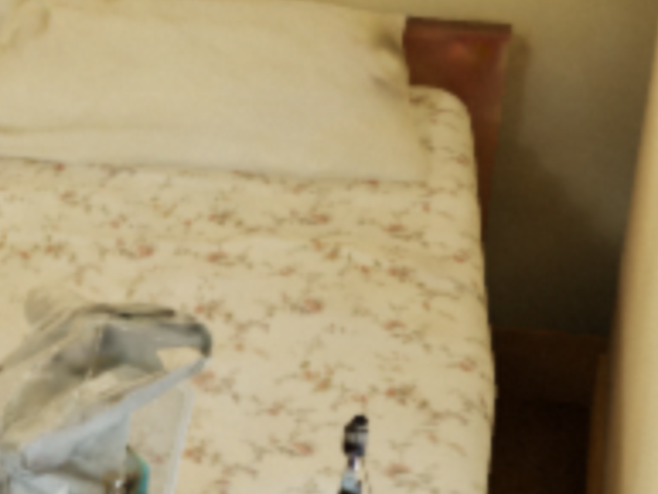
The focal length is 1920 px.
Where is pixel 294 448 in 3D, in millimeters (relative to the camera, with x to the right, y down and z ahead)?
(-50, 289, 2786)

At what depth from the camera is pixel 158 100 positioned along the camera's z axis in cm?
349.1

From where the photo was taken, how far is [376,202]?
11.358 ft

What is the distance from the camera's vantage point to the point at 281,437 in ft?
9.225

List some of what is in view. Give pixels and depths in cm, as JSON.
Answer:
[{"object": "drawstring bag", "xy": [76, 413], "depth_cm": 220.7}]

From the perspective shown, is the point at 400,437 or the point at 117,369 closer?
the point at 117,369

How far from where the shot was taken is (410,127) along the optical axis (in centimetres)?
362.8

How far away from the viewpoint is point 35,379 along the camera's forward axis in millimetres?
2227

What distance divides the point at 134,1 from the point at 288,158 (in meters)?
0.442

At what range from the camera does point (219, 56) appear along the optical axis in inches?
140.36

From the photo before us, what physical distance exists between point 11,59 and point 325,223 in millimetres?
662

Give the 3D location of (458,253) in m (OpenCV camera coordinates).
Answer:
(0.221, 0.011, 3.341)

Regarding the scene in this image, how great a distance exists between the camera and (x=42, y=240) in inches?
127.98

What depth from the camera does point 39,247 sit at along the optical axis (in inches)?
127.39

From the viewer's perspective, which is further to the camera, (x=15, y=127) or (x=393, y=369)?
(x=15, y=127)

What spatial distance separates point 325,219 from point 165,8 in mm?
558

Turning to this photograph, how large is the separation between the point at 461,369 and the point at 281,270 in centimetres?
35.6
